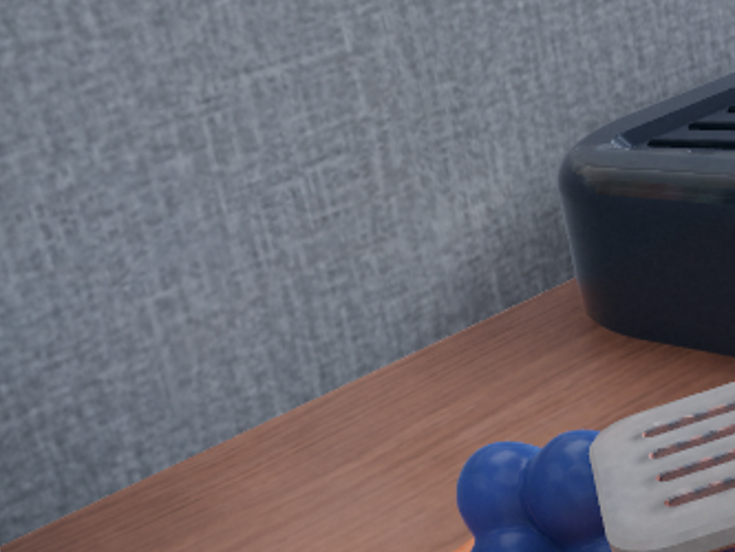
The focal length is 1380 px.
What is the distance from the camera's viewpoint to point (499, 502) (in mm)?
202

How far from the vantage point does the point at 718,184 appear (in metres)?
0.322

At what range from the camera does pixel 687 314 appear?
1.117ft

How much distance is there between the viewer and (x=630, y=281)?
353mm

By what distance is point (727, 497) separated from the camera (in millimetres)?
129
